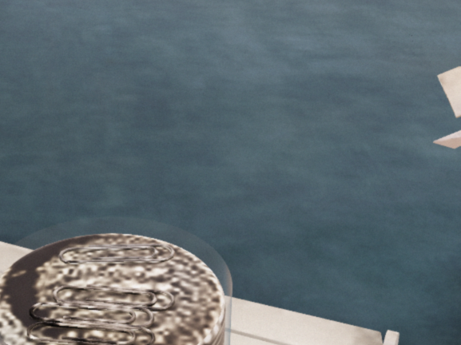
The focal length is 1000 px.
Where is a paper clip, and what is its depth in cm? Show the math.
Location: (141, 247)
Edges: (58, 255), (174, 252)
Size in pixels = √((174 − 58)² + (255 − 252)²) = 116 px
True size ≈ 2.9 cm
Distance from the camera = focal length × true size / size in pixels = 1000 × 2.9 / 116 = 25.0 cm
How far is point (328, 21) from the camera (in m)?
0.490
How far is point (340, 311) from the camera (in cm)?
28.9
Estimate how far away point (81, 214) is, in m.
0.335
